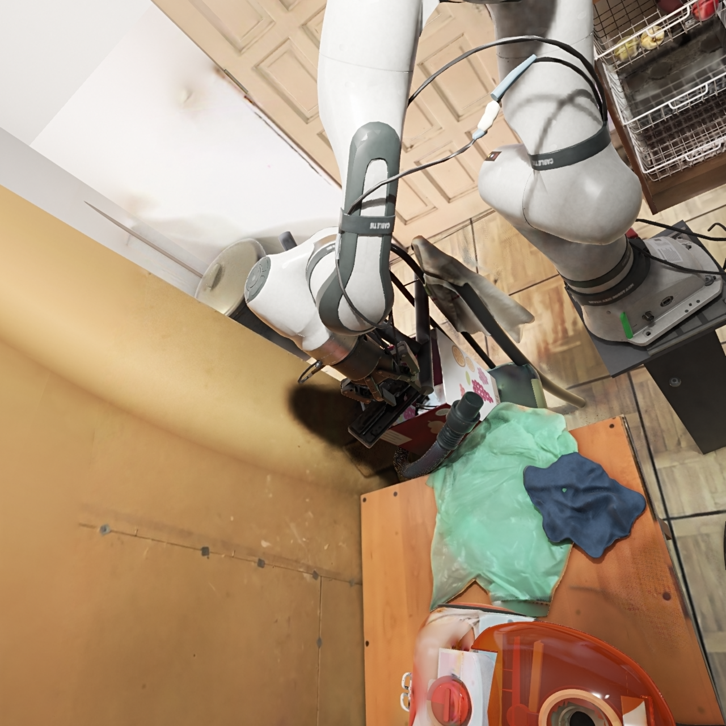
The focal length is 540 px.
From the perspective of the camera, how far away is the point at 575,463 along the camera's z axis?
2.984ft

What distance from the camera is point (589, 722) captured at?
704 mm

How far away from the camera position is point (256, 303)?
2.386 ft

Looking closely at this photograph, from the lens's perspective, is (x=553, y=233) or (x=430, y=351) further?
(x=430, y=351)

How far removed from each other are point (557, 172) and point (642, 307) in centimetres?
34.5

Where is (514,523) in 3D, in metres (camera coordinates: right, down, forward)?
(0.266, 0.282, 0.948)

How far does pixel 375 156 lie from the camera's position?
59.2 cm

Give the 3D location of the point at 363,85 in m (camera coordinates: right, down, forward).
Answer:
(0.001, -0.300, 0.581)

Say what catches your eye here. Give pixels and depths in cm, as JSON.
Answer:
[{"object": "vacuum hose", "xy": [454, 430], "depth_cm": 98.9}, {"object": "chair", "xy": [520, 380], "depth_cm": 131.3}, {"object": "white wire basket", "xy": [714, 142], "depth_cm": 157.3}, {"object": "blue cloth", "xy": [595, 518], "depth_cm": 86.1}, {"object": "thin wrinkled cloth", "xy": [440, 287], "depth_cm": 116.8}]

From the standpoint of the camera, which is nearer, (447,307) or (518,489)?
(518,489)

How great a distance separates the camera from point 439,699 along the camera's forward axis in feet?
2.336

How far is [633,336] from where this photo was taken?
3.073 feet

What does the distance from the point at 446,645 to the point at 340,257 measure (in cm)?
55.3

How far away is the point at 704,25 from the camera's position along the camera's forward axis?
5.109 ft

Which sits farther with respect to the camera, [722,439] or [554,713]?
[722,439]

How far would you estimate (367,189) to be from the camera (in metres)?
0.607

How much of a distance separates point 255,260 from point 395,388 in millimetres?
1354

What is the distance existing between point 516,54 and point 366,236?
0.269 metres
